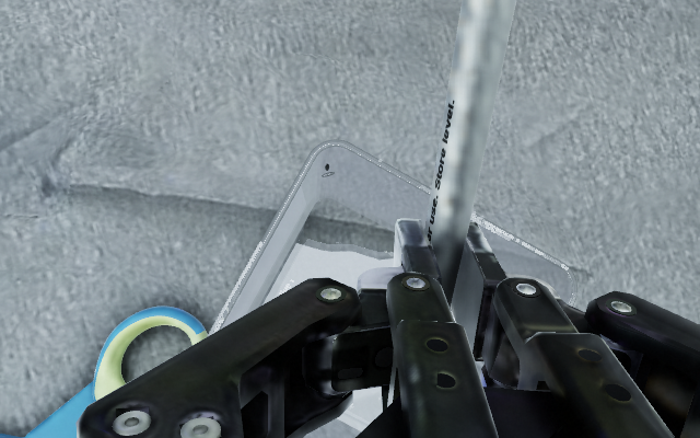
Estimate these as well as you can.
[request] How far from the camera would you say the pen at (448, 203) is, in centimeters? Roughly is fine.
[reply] approximately 15 cm
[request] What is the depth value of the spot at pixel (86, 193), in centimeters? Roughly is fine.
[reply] approximately 25 cm
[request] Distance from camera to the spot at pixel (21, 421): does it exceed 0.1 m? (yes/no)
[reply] yes
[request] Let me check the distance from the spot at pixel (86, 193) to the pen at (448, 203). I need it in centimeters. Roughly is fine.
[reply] approximately 17 cm
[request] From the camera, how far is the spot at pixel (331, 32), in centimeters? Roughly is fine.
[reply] approximately 27 cm
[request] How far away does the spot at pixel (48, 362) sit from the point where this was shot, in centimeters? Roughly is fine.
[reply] approximately 25 cm
